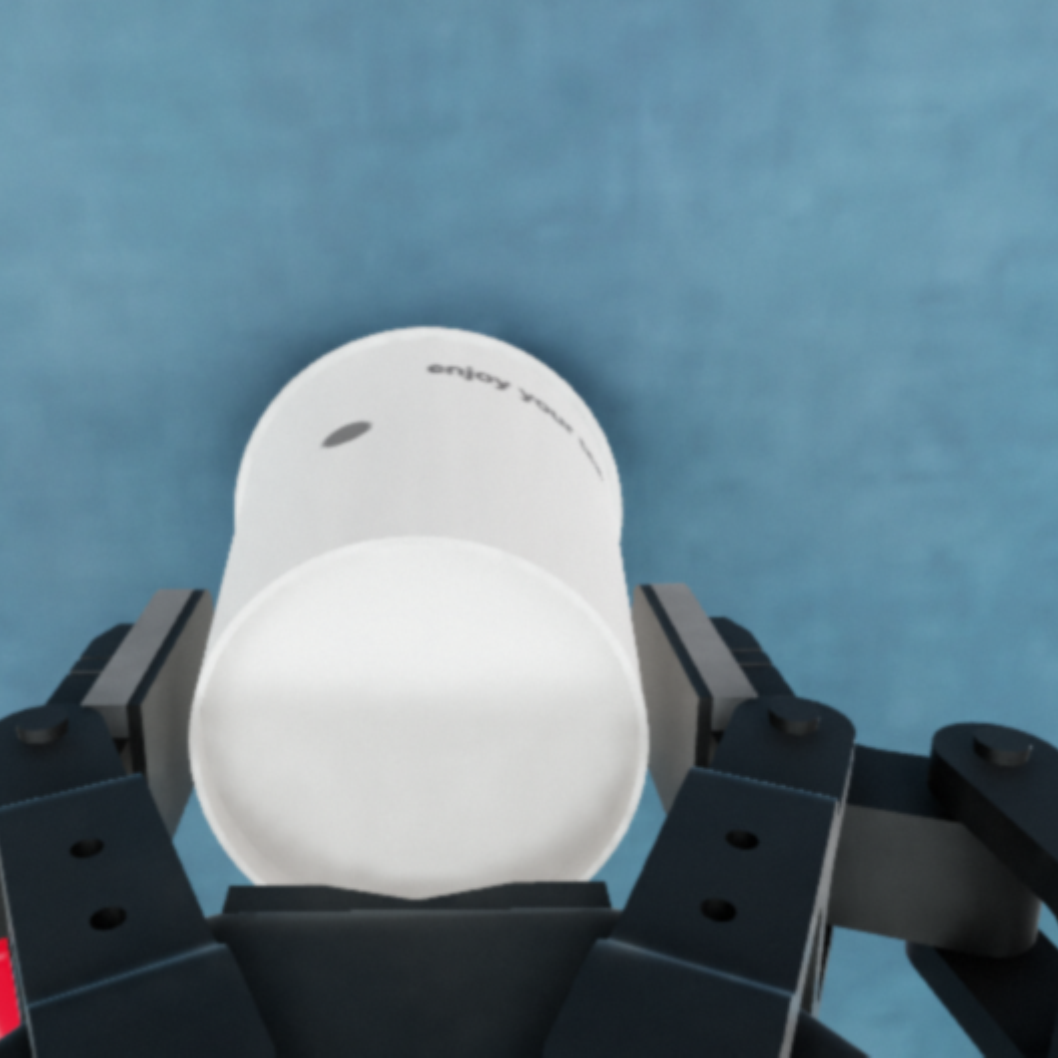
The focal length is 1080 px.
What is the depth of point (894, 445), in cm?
22.7
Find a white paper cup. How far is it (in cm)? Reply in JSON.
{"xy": [481, 525], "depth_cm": 12.3}
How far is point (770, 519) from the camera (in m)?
0.231
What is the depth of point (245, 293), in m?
0.216
